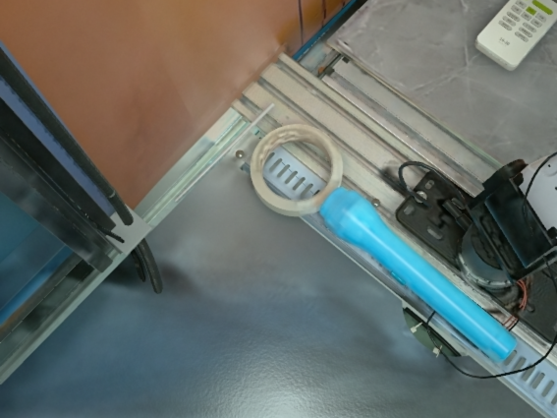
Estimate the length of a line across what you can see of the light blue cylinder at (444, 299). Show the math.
Physical span ≈ 22.7 cm
Opposite edges: (327, 196), (508, 355)
Span in the image = sqrt((508 - 327)^2 + (355 - 196)^2) = 241 px
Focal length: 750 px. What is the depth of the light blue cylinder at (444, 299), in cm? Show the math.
Depth = focal length * physical span / span in the image = 750 * 22.7 / 241 = 70.6 cm
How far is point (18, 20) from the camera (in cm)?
48.0
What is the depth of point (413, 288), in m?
0.734
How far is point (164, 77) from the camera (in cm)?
68.6
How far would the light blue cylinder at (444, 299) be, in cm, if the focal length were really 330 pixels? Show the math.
Depth = focal length * physical span / span in the image = 330 * 22.7 / 241 = 31.1 cm
